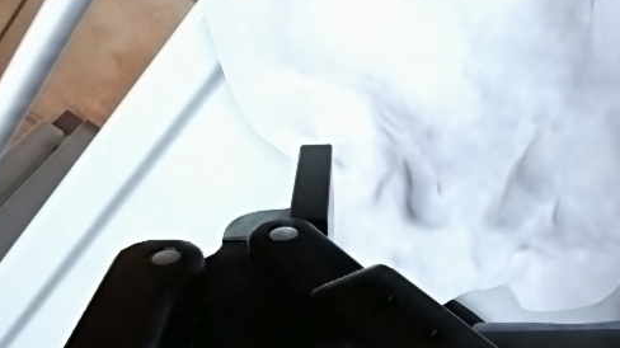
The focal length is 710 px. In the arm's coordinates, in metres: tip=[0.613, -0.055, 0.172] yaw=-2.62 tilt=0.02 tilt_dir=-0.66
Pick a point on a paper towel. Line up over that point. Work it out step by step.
Paper towel: pixel (385, 33)
Where the gripper would land: (441, 53)
Offset right in the image ≈ -0.020 m
Offset up in the image ≈ 0.007 m
Image right, in the arm's axes = (cos(yaw), sin(yaw)) = (cos(-2.62), sin(-2.62)) = (-0.867, -0.498)
Image up, in the arm's axes = (-sin(yaw), cos(yaw)) = (0.498, -0.867)
Move = offset right × image right + offset up × image up = -0.020 × (-0.867, -0.498) + 0.007 × (0.498, -0.867) = (0.021, 0.004) m
New position = tip + move = (0.613, -0.055) + (0.021, 0.004) = (0.634, -0.051) m
Length of the move = √(0.021² + 0.004²) = 0.021 m
Lined up before the move (within 0.02 m)? 0.021 ≥ 0.02, so no
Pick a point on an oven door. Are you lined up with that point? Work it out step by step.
Oven door: pixel (12, 107)
Where the gripper would land: (441, 53)
Offset right in the image ≈ -0.197 m
Offset up in the image ≈ -0.045 m
Image right, in the arm's axes = (cos(yaw), sin(yaw)) = (cos(-2.62), sin(-2.62)) = (-0.867, -0.498)
Image up, in the arm's axes = (-sin(yaw), cos(yaw)) = (0.498, -0.867)
Move = offset right × image right + offset up × image up = -0.197 × (-0.867, -0.498) + (-0.045) × (0.498, -0.867) = (0.148, 0.137) m
New position = tip + move = (0.613, -0.055) + (0.148, 0.137) = (0.761, 0.082) m
Length of the move = √(0.148² + 0.137²) = 0.202 m
Lined up (within 0.02 m)? 0.202 ≥ 0.02, so no
